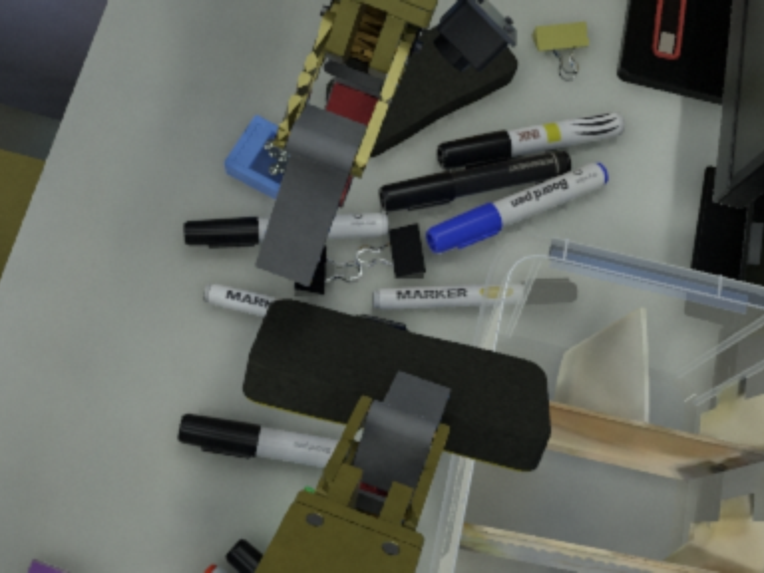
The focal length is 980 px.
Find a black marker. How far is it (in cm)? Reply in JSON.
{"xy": [472, 182], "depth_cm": 65.2}
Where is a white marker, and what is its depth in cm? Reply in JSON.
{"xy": [542, 193], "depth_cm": 65.2}
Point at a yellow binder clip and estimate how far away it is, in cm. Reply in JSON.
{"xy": [564, 34], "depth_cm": 70.6}
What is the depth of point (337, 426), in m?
0.611
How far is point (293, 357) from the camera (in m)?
0.409
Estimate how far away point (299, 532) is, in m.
0.274
